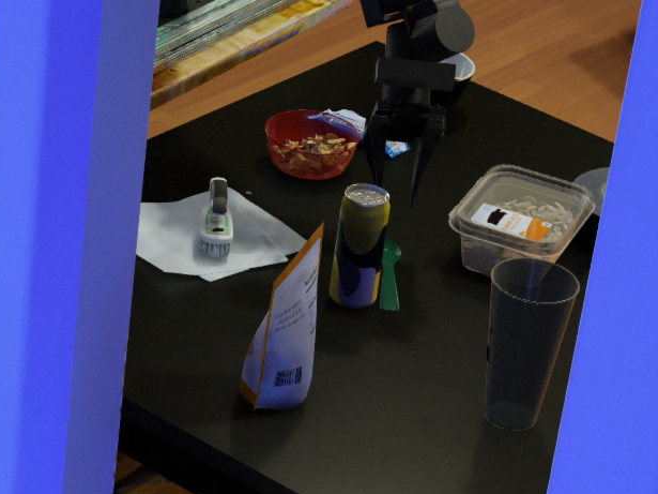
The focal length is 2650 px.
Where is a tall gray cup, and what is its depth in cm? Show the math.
Pixel: (542, 310)
Edge pixels: (527, 428), (536, 258)
Size in the image = √((536 - 527)² + (428 - 258)²) = 170 px
Real size ≈ 18.6 cm
Distance from the camera = focal length · real size / size in the image = 2650 · 18.6 / 170 = 289.9 cm
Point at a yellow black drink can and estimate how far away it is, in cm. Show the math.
Pixel: (353, 247)
Edge pixels: (350, 309), (368, 184)
Size in the image = √((368 - 350)² + (309 - 184)²) = 126 px
Real size ≈ 14.7 cm
Distance from the camera = focal length · real size / size in the image = 2650 · 14.7 / 126 = 309.2 cm
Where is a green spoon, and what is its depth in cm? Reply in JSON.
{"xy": [387, 279], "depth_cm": 313.1}
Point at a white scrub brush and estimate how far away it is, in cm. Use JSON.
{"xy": [216, 205], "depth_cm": 312.6}
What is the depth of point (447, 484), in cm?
278.6
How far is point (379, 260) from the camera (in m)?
3.053
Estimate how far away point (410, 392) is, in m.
2.936
